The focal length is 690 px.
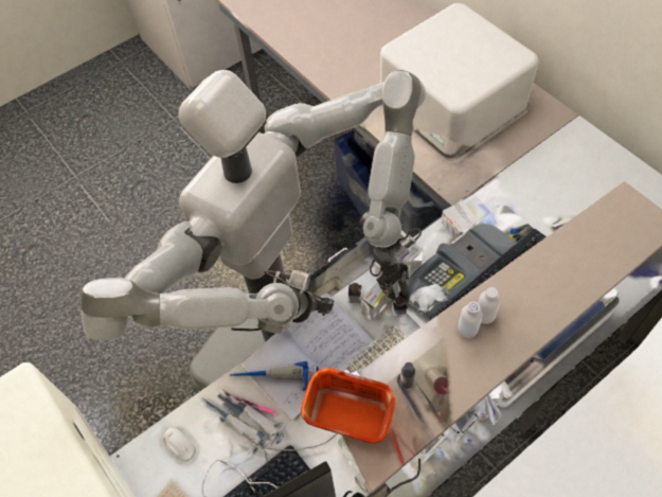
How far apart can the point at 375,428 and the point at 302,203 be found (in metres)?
2.041

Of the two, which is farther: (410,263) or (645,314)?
(645,314)

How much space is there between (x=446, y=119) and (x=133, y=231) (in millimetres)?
1788

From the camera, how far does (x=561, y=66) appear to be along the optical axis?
235.7 centimetres

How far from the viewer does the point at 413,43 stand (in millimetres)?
2313

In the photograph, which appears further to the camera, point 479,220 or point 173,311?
point 479,220

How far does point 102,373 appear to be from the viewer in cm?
296.7

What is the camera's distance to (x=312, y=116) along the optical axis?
6.013ft

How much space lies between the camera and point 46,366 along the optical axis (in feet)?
9.839

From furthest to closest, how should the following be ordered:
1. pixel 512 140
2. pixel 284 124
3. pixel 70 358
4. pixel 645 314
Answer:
pixel 70 358
pixel 645 314
pixel 512 140
pixel 284 124

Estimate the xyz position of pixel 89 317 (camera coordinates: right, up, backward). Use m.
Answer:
(-0.487, -0.139, -1.389)

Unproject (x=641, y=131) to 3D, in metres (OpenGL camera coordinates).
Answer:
(1.008, 0.378, -2.235)

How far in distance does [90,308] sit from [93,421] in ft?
5.468

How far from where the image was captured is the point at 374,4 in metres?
2.792

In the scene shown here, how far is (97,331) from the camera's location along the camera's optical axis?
140.0 cm

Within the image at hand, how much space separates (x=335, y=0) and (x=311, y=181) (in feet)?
3.091

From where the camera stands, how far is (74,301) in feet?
10.380

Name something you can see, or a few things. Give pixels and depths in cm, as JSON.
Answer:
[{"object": "cream test tube rack", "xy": [367, 361], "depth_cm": 196.9}, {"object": "laboratory appliance", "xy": [454, 116], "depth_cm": 216.8}, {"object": "white gauze", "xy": [434, 293], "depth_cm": 194.9}, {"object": "orange basket", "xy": [324, 406], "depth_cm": 148.1}]
